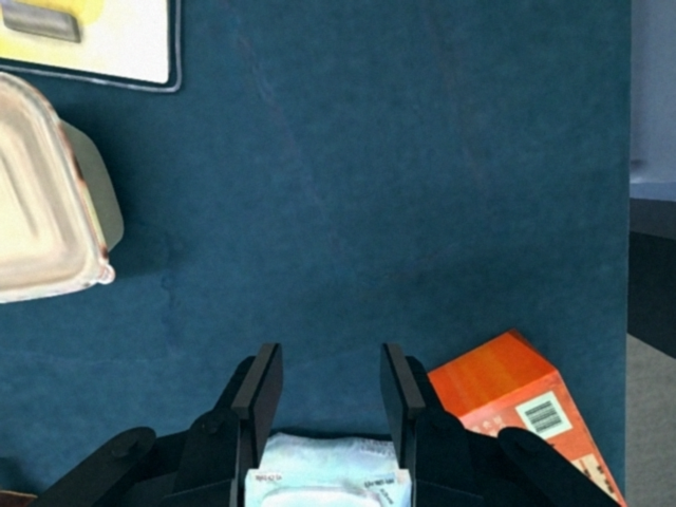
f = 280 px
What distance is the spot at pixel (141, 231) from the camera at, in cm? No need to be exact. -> Roughly 23 cm.
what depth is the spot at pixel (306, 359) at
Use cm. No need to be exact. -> 26 cm, roughly.
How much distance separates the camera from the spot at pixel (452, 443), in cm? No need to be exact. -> 7 cm.
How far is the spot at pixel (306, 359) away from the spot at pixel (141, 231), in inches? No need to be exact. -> approx 7 in
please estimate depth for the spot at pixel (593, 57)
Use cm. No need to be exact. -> Roughly 20 cm.
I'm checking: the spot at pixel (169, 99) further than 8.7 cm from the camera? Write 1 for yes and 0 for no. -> 1
